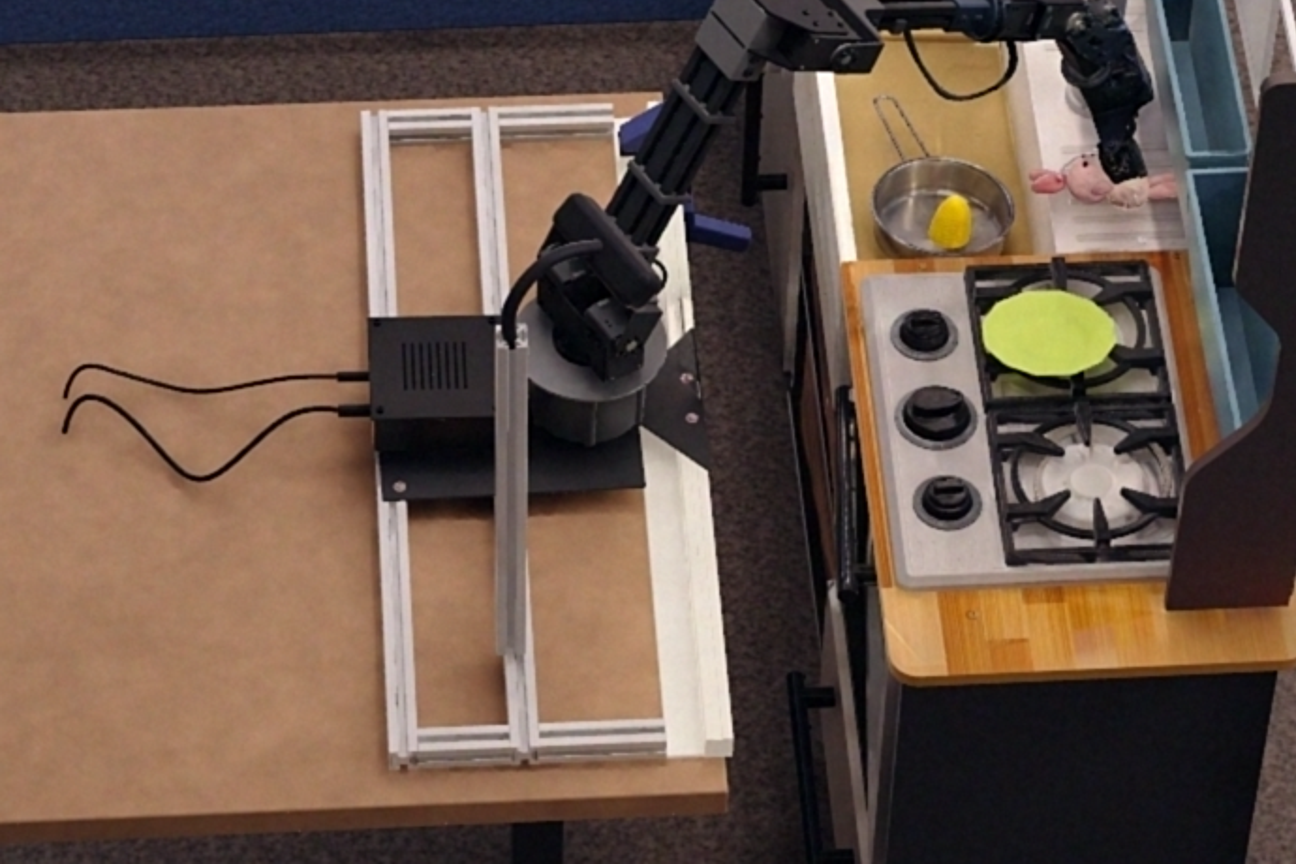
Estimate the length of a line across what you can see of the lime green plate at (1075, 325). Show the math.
Physical size ≈ 9.5 cm
Opposite edges: (982, 333), (1115, 333)
Size in pixels = 1115 - 982 = 133 px
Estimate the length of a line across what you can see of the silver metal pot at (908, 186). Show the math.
Physical size ≈ 8.7 cm
Opposite edges: (881, 177), (995, 177)
Size in pixels = 995 - 881 = 114 px
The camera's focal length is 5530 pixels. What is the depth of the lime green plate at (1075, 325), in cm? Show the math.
Depth = focal length × physical size / size in pixels = 5530 × 9.5 / 133 = 395.0 cm
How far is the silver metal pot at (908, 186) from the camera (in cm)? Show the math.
Depth = focal length × physical size / size in pixels = 5530 × 8.7 / 114 = 422.0 cm
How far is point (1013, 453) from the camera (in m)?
3.905
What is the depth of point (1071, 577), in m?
3.849
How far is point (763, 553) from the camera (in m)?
4.551
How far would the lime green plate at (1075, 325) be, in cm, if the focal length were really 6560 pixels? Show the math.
Depth = focal length × physical size / size in pixels = 6560 × 9.5 / 133 = 468.6 cm
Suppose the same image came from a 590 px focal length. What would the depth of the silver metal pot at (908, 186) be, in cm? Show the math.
Depth = focal length × physical size / size in pixels = 590 × 8.7 / 114 = 45.0 cm
